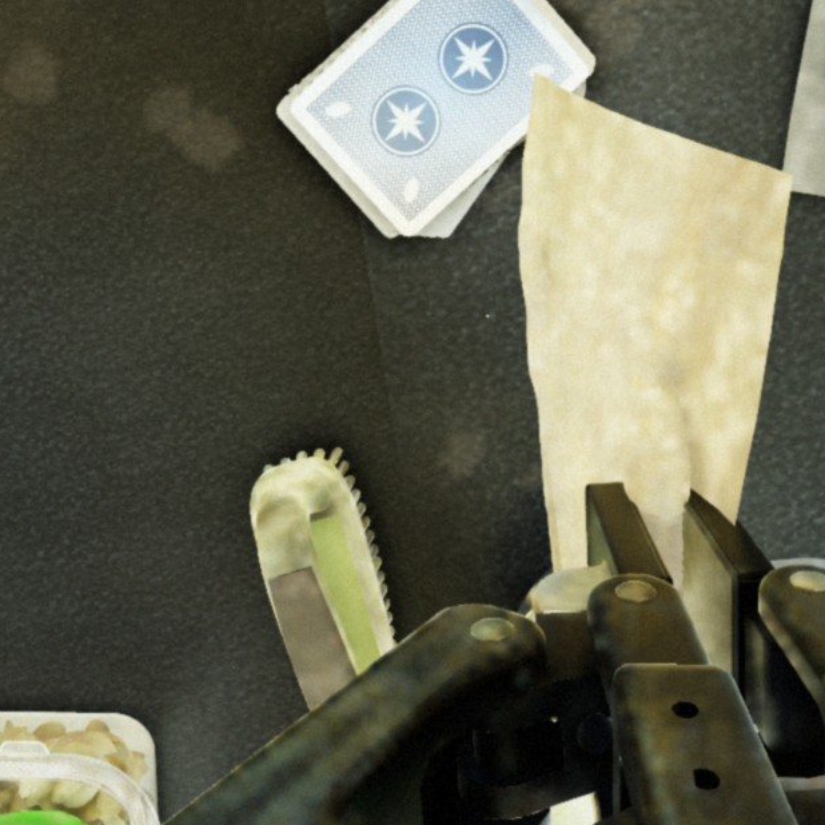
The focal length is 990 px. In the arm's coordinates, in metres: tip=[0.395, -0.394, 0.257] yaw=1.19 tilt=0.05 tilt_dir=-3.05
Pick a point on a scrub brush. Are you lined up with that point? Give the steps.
Scrub brush: pixel (351, 613)
Where the gripper would land: (541, 310)
Offset right in the picture ≈ -0.076 m
Offset up in the picture ≈ -0.106 m
Picture right, in the arm's axes = (cos(yaw), sin(yaw)) = (cos(1.19), sin(1.19)) = (0.372, 0.928)
Picture up, in the arm's axes = (-sin(yaw), cos(yaw)) = (-0.928, 0.372)
Move = offset right · picture right + offset up · picture up = -0.076 · (0.372, 0.928) + (-0.106) · (-0.928, 0.372) = (0.070, -0.110) m
New position = tip + move = (0.395, -0.394) + (0.070, -0.110) = (0.465, -0.504) m
Distance to move = √(0.070² + (-0.110)²) = 0.130 m
Lined up (within 0.02 m)? 0.130 ≥ 0.02, so no
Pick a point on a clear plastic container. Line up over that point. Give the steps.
Clear plastic container: pixel (98, 744)
Where the gripper would land: (541, 310)
Offset right in the picture ≈ -0.176 m
Offset up in the picture ≈ -0.155 m
Picture right, in the arm's axes = (cos(yaw), sin(yaw)) = (cos(1.19), sin(1.19)) = (0.372, 0.928)
Picture up, in the arm's axes = (-sin(yaw), cos(yaw)) = (-0.928, 0.372)
Move = offset right · picture right + offset up · picture up = -0.176 · (0.372, 0.928) + (-0.155) · (-0.928, 0.372) = (0.078, -0.221) m
New position = tip + move = (0.395, -0.394) + (0.078, -0.221) = (0.473, -0.615) m
Distance to move = √(0.078² + (-0.221)²) = 0.234 m
Lined up already (within 0.02 m)? 0.234 ≥ 0.02, so no
